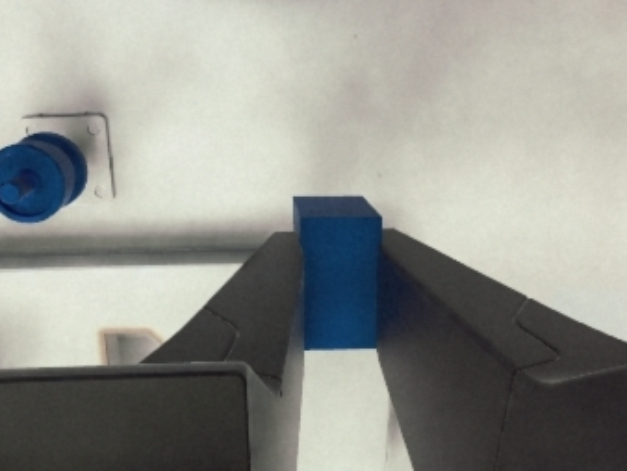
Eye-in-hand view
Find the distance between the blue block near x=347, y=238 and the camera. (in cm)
10.1 centimeters
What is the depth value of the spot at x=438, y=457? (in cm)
8.2 centimeters
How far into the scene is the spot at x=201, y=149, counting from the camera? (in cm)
13.9 centimeters
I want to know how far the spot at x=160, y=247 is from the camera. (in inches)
5.6 inches
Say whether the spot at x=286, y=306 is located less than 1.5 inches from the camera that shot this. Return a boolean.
False
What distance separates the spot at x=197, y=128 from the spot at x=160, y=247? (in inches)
1.0 inches
